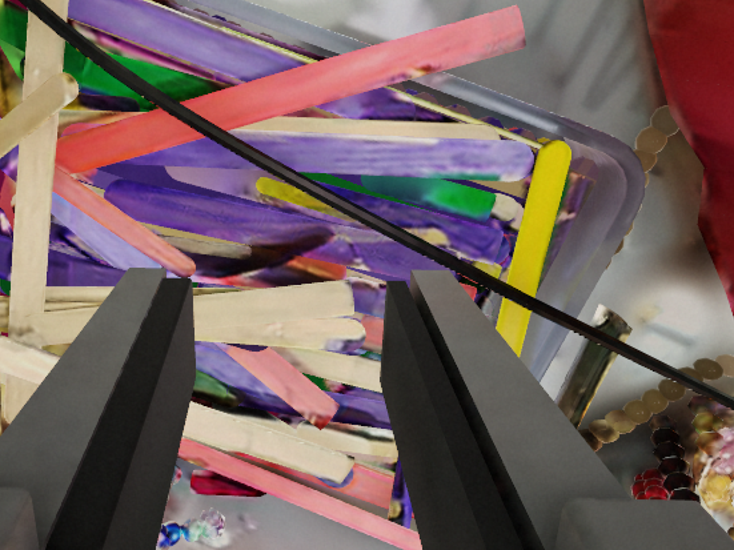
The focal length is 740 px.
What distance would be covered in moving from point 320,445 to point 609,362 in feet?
0.376

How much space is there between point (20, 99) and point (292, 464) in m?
0.140

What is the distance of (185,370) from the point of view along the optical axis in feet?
0.239

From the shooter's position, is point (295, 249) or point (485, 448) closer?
point (485, 448)

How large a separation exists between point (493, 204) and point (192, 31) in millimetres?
91

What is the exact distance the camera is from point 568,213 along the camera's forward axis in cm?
23.2

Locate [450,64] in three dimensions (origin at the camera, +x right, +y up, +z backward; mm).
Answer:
(19, 51, -191)

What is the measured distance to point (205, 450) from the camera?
0.233m

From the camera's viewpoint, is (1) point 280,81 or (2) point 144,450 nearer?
(2) point 144,450

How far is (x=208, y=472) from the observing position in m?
0.240

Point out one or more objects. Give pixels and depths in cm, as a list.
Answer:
- glue gun cable (433, 252): 20.2 cm

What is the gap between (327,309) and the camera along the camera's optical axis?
0.645ft

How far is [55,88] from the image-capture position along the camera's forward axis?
179 millimetres

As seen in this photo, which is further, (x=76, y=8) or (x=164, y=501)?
(x=76, y=8)

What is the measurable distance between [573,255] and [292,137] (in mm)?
92

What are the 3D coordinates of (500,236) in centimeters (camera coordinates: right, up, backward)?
(3.5, 1.0, -21.0)

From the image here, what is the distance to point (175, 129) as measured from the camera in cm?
19.0

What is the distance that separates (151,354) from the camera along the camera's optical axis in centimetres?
6.0
